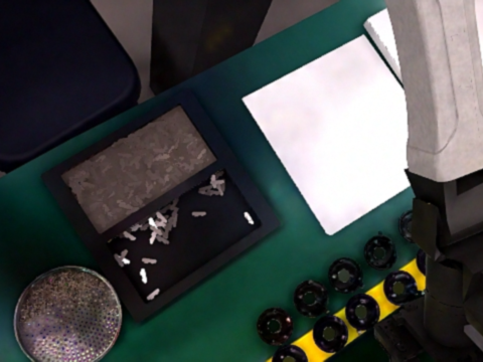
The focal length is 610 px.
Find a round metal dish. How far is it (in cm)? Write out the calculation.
Pixel: (71, 319)
Endpoints: (14, 313), (121, 313)
Size in pixels = 121 − 14 = 107 px
Actual size ≈ 11.3 cm
Depth = focal length × actual size ÷ size in pixels = 610 × 11.3 ÷ 107 = 64.4 cm
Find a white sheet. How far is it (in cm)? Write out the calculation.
Pixel: (353, 160)
Endpoints: (304, 65), (388, 199)
Size in pixels = √((388 − 304)² + (199 − 65)²) = 158 px
Actual size ≈ 20.2 cm
Depth = focal length × actual size ÷ size in pixels = 610 × 20.2 ÷ 158 = 78.0 cm
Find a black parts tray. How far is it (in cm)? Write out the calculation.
Pixel: (223, 222)
Endpoints: (88, 249), (233, 153)
Size in pixels = √((233 − 88)² + (249 − 153)²) = 174 px
Actual size ≈ 20.2 cm
Depth = focal length × actual size ÷ size in pixels = 610 × 20.2 ÷ 174 = 70.8 cm
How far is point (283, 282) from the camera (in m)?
0.731
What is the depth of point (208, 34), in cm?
98.2
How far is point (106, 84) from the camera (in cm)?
104.6
